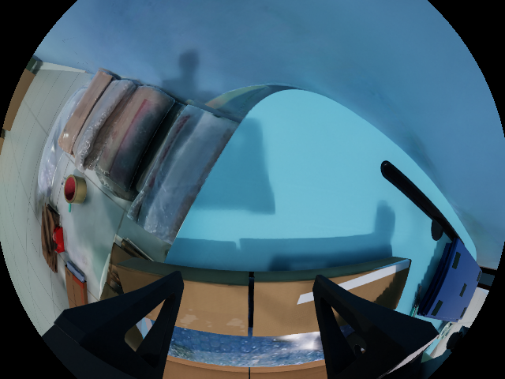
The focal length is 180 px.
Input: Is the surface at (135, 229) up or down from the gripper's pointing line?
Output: Down
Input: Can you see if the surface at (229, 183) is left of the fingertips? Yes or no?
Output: Yes
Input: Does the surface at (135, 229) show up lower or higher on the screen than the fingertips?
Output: Higher
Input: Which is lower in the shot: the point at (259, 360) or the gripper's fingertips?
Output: The point at (259, 360)
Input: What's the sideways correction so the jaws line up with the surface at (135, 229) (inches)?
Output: Left by 12.7 in
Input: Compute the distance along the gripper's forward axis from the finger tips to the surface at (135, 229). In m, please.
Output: 0.281 m
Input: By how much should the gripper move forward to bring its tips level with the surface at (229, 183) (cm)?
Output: 7.5 cm
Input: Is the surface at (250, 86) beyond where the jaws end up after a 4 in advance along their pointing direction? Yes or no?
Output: Yes
